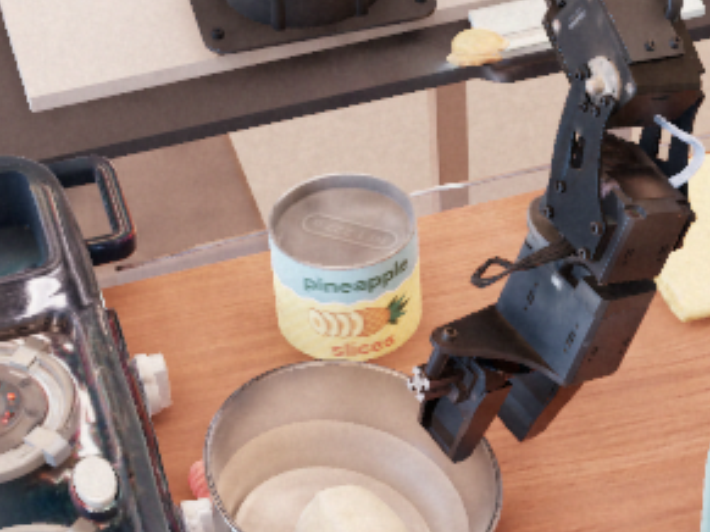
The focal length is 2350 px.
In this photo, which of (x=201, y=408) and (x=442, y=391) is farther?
(x=201, y=408)

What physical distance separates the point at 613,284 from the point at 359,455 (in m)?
0.163

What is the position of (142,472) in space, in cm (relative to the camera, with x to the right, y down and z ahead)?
(-8.5, 8.3, 94.0)

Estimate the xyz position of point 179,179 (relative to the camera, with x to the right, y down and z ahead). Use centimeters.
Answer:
(-11.0, -5.4, 147.1)

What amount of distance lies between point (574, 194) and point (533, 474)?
0.590 ft

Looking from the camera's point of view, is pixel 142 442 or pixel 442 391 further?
pixel 142 442

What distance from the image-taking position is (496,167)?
2.285m

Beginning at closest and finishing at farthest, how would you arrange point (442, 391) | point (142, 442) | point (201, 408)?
1. point (442, 391)
2. point (142, 442)
3. point (201, 408)

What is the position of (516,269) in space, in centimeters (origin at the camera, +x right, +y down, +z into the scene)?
(5.8, 0.1, 85.6)

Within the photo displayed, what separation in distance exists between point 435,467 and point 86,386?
0.150 metres

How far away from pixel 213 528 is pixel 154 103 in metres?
0.331

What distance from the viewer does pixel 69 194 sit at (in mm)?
1466

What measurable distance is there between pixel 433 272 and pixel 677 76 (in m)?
0.274

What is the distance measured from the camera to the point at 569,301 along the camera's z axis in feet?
2.858

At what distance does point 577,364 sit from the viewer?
87.6cm

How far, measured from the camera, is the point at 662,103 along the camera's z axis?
2.754 feet

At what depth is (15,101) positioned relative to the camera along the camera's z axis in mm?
1216

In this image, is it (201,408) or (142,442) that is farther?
(201,408)

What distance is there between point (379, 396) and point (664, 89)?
0.203 metres

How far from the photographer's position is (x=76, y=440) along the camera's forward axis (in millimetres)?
959

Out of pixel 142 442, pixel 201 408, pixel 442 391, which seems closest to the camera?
pixel 442 391

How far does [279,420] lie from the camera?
0.964 meters

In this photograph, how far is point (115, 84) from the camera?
1210mm
